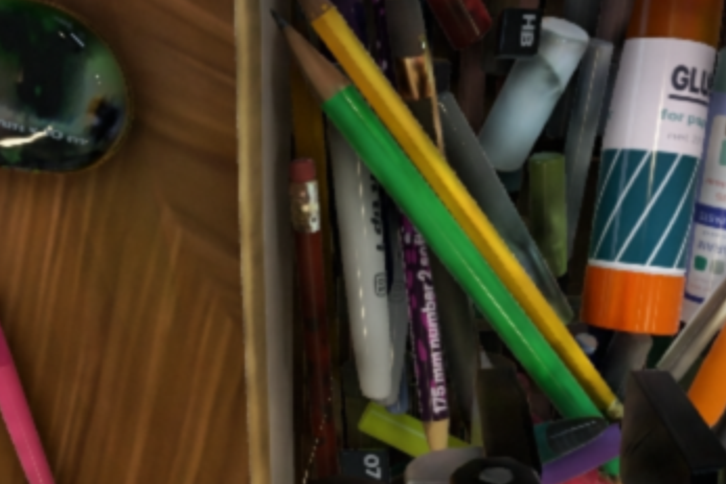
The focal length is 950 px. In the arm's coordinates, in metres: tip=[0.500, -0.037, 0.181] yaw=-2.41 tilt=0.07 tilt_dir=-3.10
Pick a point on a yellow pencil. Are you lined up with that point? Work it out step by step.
Yellow pencil: at (524, 288)
Spot straight below the gripper: (493, 262)
Gap right in the picture: about 0.008 m
Gap up in the picture: about -0.007 m
Picture right, in the arm's axes = (cos(yaw), sin(yaw)) = (cos(-2.41), sin(-2.41)) = (-0.744, -0.668)
Picture up, in the arm's axes = (-sin(yaw), cos(yaw)) = (0.668, -0.744)
Move = gap right * picture right + gap up * picture up = 0.008 * (-0.744, -0.668) + (-0.007) * (0.668, -0.744) = (-0.011, 0.000) m
Goal = tip + move = (0.500, -0.037) + (-0.011, 0.000) = (0.489, -0.037) m
Distance to move = sqrt((-0.011)^2 + 0.000^2) = 0.011 m
Lined up (within 0.02 m)? 0.011 < 0.02, so yes
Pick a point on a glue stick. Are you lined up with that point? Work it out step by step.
Glue stick: at (664, 24)
Spot straight below the gripper: (493, 262)
Gap right in the picture: about 0.046 m
Gap up in the picture: about 0.056 m
Picture right, in the arm's axes = (cos(yaw), sin(yaw)) = (cos(-2.41), sin(-2.41)) = (-0.744, -0.668)
Picture up, in the arm's axes = (-sin(yaw), cos(yaw)) = (0.668, -0.744)
Move = gap right * picture right + gap up * picture up = 0.046 * (-0.744, -0.668) + 0.056 * (0.668, -0.744) = (0.003, -0.072) m
Goal = tip + move = (0.500, -0.037) + (0.003, -0.072) = (0.503, -0.109) m
Distance to move = sqrt(0.003^2 + (-0.072)^2) = 0.072 m
Lined up (within 0.02 m)? 0.072 >= 0.02, so no
